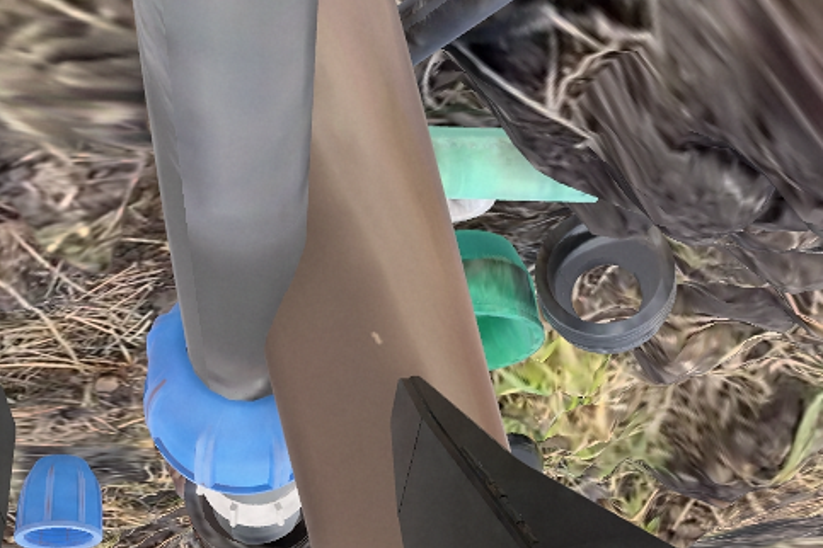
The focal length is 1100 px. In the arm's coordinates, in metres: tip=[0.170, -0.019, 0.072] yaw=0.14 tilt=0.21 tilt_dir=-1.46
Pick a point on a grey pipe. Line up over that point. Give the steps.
Grey pipe: pixel (244, 70)
Where the gripper would land: (204, 77)
Gap right in the picture ≈ 0.006 m
Gap up in the picture ≈ 0.001 m
Picture right, in the arm's axes = (cos(yaw), sin(yaw)) = (cos(0.14), sin(0.14)) = (0.990, 0.140)
Picture up, in the arm's axes = (-sin(yaw), cos(yaw)) = (-0.140, 0.990)
Move = gap right · picture right + gap up · picture up = 0.006 · (0.990, 0.140) + 0.001 · (-0.140, 0.990) = (0.006, 0.002) m
Target = tip + move = (0.170, -0.019) + (0.006, 0.002) = (0.176, -0.017) m
Length of the move = √(0.006² + 0.002²) = 0.006 m
Lined up already (within 0.02 m)? 0.006 < 0.02, so yes
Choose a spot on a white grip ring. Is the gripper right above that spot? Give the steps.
White grip ring: pixel (264, 514)
Where the gripper would land: (204, 77)
Gap right in the picture ≈ 0.011 m
Gap up in the picture ≈ -0.175 m
Picture right, in the arm's axes = (cos(yaw), sin(yaw)) = (cos(0.14), sin(0.14)) = (0.990, 0.140)
Picture up, in the arm's axes = (-sin(yaw), cos(yaw)) = (-0.140, 0.990)
Move = gap right · picture right + gap up · picture up = 0.011 · (0.990, 0.140) + (-0.175) · (-0.140, 0.990) = (0.035, -0.172) m
Target = tip + move = (0.170, -0.019) + (0.035, -0.172) = (0.205, -0.191) m
Length of the move = √(0.035² + (-0.172)²) = 0.176 m
Lined up (within 0.02 m)? 0.176 ≥ 0.02, so no
